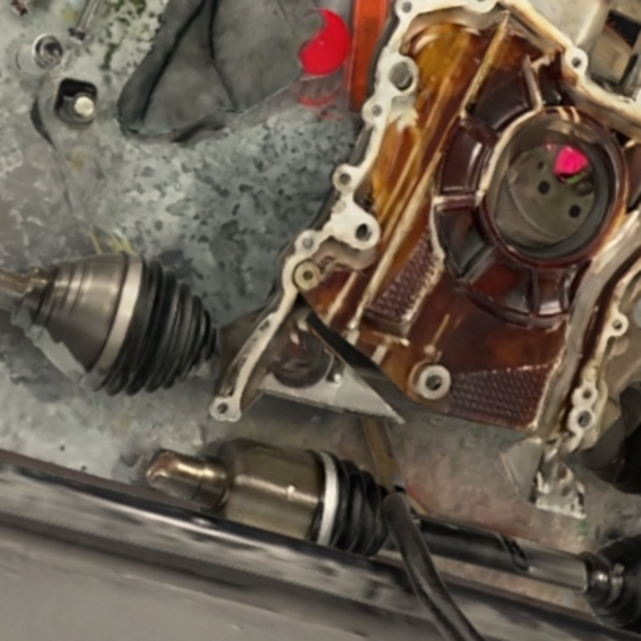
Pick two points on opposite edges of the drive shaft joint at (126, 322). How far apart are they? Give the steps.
True size ≈ 13.3 cm
Opposite edges: (30, 337), (209, 311)
Apparent size = √((209 − 30)² + (337 − 311)²) = 181 px
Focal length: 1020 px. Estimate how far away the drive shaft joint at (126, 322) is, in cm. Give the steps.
Depth = focal length × true size ÷ apparent size = 1020 × 13.3 ÷ 181 = 75.0 cm
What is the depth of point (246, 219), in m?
0.818
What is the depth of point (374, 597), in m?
0.696
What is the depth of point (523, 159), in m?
0.735
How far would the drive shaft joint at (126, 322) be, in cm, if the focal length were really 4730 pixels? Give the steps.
Depth = focal length × true size ÷ apparent size = 4730 × 13.3 ÷ 181 = 347.6 cm
